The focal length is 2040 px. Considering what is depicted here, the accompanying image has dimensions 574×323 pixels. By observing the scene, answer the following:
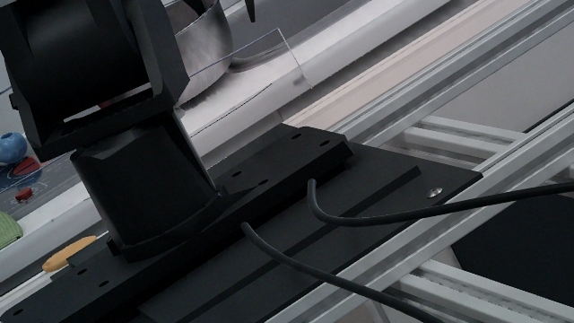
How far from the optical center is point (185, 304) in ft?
3.315

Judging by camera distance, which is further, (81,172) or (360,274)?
(81,172)

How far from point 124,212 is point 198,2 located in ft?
1.272

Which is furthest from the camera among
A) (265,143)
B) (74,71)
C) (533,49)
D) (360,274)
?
(533,49)

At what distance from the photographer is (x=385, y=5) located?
140.4cm

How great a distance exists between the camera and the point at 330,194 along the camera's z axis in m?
1.053

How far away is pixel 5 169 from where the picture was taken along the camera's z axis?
1.489 m

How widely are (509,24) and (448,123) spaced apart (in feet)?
0.277

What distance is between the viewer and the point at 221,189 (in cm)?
106.4

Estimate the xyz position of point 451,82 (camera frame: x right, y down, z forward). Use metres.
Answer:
(0.097, -0.047, 1.202)

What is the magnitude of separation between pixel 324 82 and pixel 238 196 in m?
0.336

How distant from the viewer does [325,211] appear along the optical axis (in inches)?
40.70

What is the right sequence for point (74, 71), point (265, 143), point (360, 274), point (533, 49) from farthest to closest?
point (533, 49), point (265, 143), point (74, 71), point (360, 274)

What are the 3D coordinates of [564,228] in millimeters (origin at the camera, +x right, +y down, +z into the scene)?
(200, 48, 1466)

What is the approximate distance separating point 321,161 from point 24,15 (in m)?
0.172

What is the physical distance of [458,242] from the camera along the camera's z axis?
1435mm

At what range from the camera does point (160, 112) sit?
1.054 meters

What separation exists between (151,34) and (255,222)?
0.112 meters

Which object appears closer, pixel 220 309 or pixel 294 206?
pixel 220 309

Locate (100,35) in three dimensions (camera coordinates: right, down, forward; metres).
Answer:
(-0.094, -0.064, 1.029)

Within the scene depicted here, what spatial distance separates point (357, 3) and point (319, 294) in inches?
19.71

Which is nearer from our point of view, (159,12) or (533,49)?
(159,12)

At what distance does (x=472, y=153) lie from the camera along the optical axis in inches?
43.71
